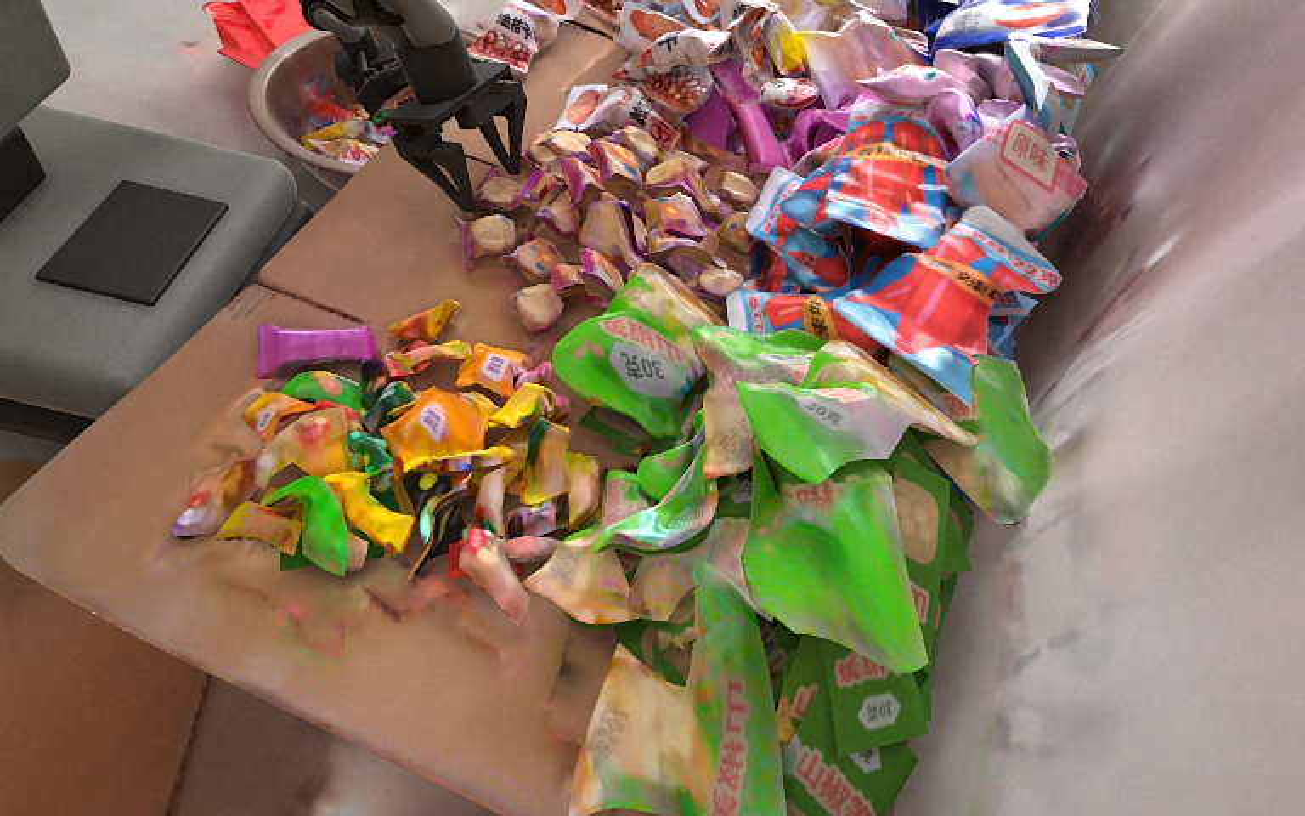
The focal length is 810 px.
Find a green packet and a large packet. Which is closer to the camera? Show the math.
Green packet: pixel (639, 361), depth: about 64.5 cm
Large packet: pixel (673, 573), depth: about 51.1 cm
Depths: 51.1 < 64.5
Answer: large packet
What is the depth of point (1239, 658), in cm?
35.7
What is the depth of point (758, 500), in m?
0.508
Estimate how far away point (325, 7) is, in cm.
127.7
